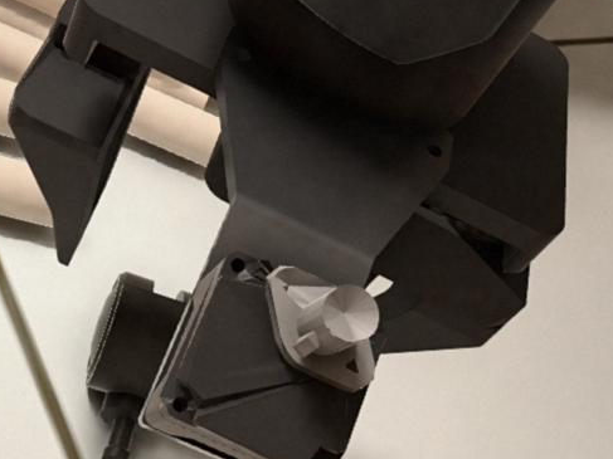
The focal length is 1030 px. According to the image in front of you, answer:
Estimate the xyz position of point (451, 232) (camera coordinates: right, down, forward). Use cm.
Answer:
(2.9, 0.1, 20.8)

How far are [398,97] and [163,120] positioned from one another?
0.652 ft

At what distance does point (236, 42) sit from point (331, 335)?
79 mm

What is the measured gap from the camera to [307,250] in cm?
16.6

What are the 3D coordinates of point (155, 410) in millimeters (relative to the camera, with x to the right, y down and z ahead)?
(-21, 25, 142)

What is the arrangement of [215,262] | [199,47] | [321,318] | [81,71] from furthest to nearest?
[81,71] → [199,47] → [215,262] → [321,318]

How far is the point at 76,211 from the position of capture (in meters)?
0.234

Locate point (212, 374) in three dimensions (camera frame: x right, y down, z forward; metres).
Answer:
(-0.013, 0.019, 0.136)

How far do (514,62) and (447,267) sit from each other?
0.052 meters

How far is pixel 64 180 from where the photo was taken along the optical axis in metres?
0.220

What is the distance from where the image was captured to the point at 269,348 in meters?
0.140

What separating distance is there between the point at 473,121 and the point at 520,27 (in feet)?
0.098

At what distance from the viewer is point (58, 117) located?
0.666ft

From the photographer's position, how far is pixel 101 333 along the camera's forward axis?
29.6 centimetres

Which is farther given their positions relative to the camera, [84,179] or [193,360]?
[84,179]

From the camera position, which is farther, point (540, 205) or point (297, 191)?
point (540, 205)

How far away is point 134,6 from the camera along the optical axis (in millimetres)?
188

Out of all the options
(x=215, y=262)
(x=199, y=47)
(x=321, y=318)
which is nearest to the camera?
(x=321, y=318)

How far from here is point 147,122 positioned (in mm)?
376

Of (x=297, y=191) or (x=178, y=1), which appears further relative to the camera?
(x=178, y=1)

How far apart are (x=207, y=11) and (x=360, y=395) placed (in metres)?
0.088

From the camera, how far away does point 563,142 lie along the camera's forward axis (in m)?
0.221
